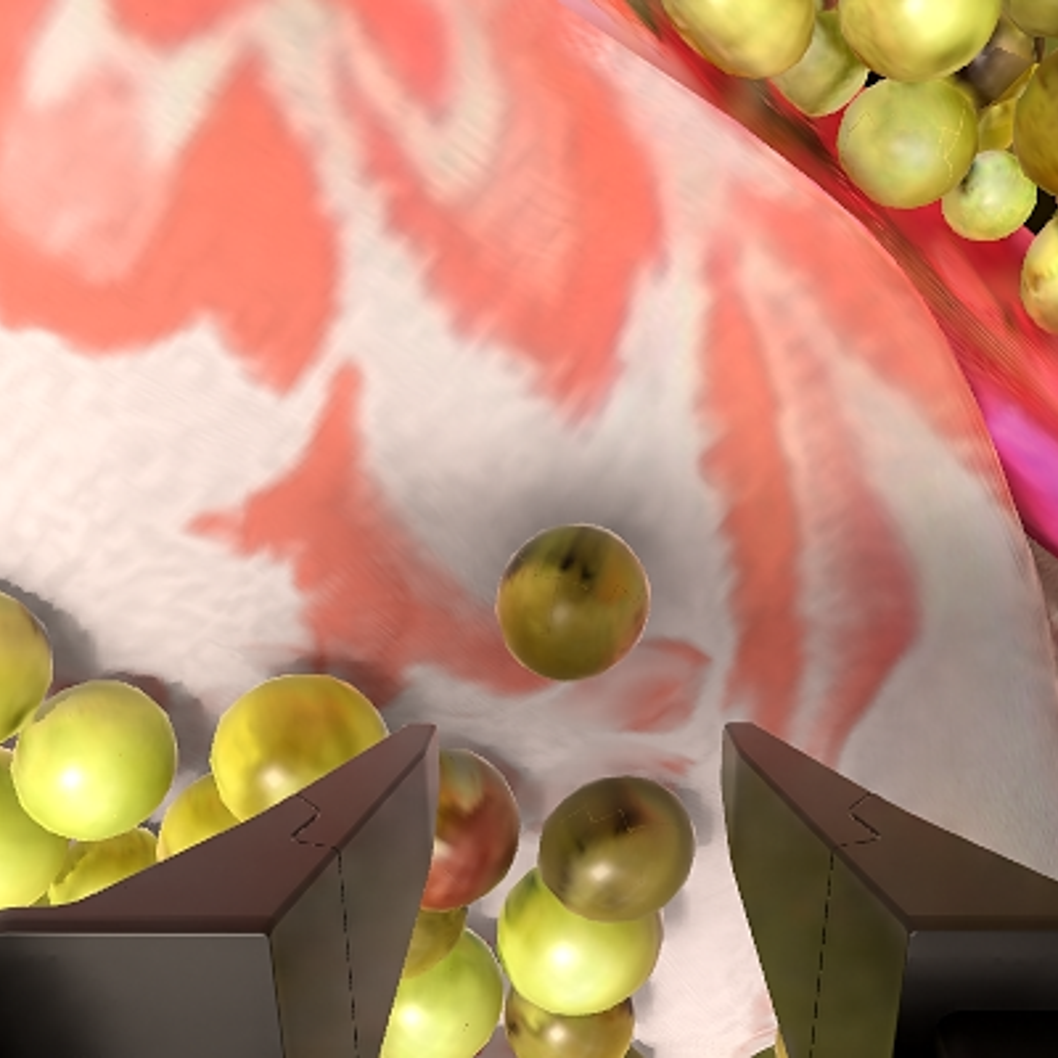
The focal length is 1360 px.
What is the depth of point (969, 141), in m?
0.284
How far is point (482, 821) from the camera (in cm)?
26.2
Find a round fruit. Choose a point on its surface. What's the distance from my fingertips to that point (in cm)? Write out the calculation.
Where the fingertips would meet: at (580, 744), depth: about 19.1 cm
Round fruit: at (588, 614), depth: about 22.2 cm
Forward = object depth - fingertip depth = 22.2 - 19.1 = 3.1 cm
Right of the fingertips: about 0.2 cm
Down from the fingertips: about -1.6 cm
Distance = sqrt(forward^2 + right^2 + down^2) = sqrt(3.1^2 + 0.2^2 + (-1.6)^2) = 3.5 cm
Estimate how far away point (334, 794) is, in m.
0.154
